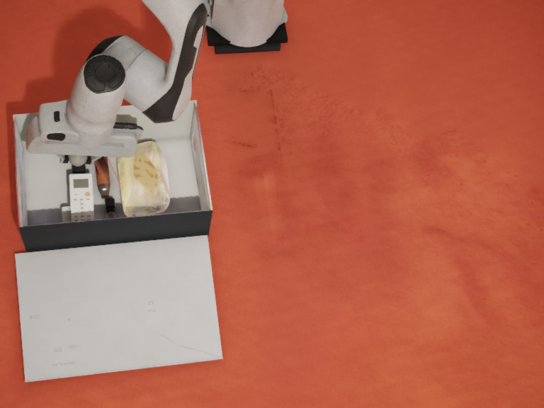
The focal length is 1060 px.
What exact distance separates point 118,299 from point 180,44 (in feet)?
1.610

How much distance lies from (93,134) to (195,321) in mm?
385

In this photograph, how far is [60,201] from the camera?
2.032 meters

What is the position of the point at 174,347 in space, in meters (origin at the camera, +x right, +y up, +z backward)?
(-0.175, -0.257, -1.895)

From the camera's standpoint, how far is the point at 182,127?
209.5 cm

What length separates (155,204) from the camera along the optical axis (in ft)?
6.528

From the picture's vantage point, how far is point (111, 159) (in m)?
2.089

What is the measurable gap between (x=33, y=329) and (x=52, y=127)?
1.186 feet

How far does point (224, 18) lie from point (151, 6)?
50.2 centimetres

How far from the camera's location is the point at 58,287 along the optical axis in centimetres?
192.6

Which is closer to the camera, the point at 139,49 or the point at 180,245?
the point at 139,49

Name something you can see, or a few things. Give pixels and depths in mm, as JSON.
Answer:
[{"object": "white remote control", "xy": [86, 208], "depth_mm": 1978}, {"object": "clear flat strip", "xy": [112, 184], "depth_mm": 2035}, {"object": "white box lid", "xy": [110, 297], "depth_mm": 1927}]

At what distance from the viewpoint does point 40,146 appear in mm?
1907

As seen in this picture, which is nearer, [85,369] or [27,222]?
[85,369]

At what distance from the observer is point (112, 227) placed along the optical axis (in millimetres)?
1922

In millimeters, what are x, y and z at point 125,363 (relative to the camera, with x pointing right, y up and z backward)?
(-259, -283, -1872)

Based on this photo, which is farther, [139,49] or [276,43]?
[276,43]

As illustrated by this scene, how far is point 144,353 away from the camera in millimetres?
1885
